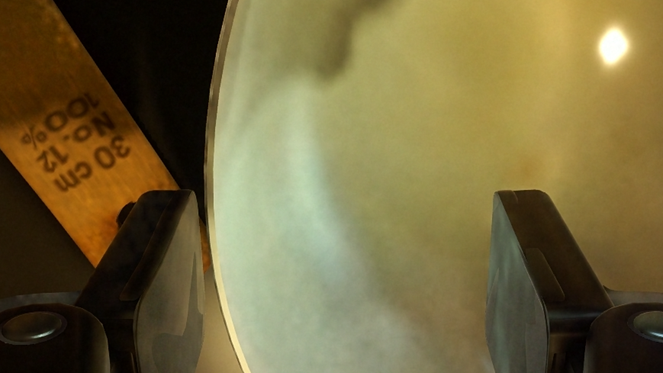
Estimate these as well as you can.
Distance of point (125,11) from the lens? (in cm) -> 17.3 cm
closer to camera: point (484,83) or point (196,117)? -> point (196,117)
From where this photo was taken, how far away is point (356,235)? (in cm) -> 19.8 cm
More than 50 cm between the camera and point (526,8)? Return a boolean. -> false
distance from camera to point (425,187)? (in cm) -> 21.4 cm
